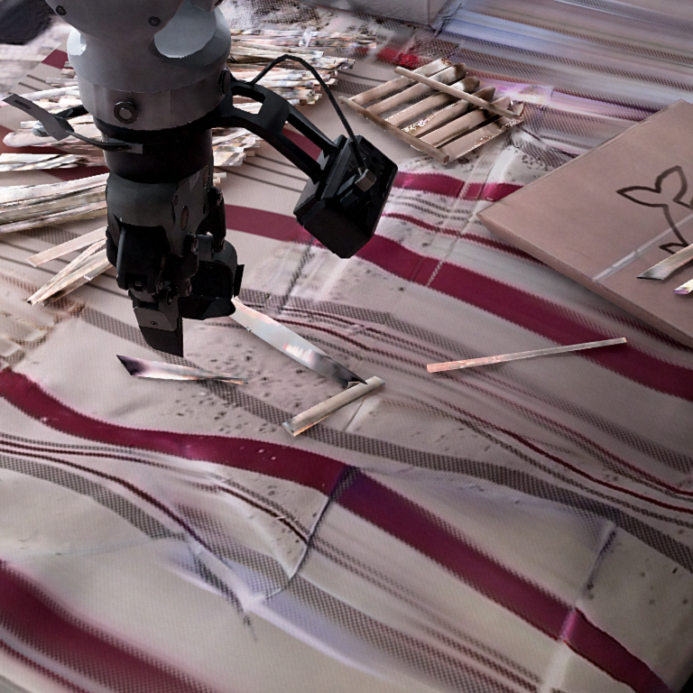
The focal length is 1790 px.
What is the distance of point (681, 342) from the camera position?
3.425 ft

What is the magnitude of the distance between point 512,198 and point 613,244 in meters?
0.077

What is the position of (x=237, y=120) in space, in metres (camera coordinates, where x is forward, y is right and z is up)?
(0.906, -0.055, 0.115)

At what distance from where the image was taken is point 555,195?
44.92 inches

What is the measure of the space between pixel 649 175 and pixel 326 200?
325 mm

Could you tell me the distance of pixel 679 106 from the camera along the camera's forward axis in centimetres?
121.7

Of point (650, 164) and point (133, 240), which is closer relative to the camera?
point (133, 240)

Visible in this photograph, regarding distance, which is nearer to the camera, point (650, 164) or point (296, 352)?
point (296, 352)

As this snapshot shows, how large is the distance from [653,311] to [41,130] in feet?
1.230

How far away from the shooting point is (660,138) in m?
1.188

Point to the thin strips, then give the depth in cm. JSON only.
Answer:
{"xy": [61, 158], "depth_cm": 118.9}

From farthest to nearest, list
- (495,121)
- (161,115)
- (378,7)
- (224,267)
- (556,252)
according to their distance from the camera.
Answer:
(378,7)
(495,121)
(556,252)
(224,267)
(161,115)

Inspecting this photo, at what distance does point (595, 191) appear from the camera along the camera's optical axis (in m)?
1.143

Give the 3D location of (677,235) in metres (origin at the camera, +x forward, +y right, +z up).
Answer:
(1.106, 0.205, 0.068)

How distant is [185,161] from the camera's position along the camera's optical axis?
910 millimetres

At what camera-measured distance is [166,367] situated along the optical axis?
1.031 metres

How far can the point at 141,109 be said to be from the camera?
0.874 meters

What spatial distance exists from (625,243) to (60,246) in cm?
34.8
